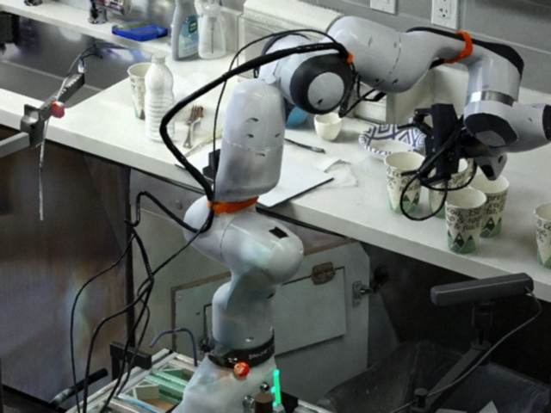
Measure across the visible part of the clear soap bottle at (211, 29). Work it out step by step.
Physical span ≈ 5.6 cm
Edge pixels: (200, 29), (223, 29)
Span in pixels = 223 − 200 = 23 px
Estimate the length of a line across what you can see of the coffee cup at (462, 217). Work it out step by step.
Physical span ≈ 13.6 cm
Edge pixels: (456, 252), (468, 187)
Span in pixels = √((468 − 456)² + (252 − 187)²) = 66 px
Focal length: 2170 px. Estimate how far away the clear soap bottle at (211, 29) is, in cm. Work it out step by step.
Depth = focal length × physical span / span in pixels = 2170 × 5.6 / 23 = 528.3 cm
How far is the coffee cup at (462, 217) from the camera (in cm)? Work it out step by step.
Depth = focal length × physical span / span in pixels = 2170 × 13.6 / 66 = 447.2 cm
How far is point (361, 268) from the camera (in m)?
4.587
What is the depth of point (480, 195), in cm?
440.7
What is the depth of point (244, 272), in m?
3.839
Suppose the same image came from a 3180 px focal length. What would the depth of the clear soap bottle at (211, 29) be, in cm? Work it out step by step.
Depth = focal length × physical span / span in pixels = 3180 × 5.6 / 23 = 774.3 cm
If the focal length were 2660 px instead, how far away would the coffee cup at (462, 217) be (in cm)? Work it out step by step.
Depth = focal length × physical span / span in pixels = 2660 × 13.6 / 66 = 548.1 cm
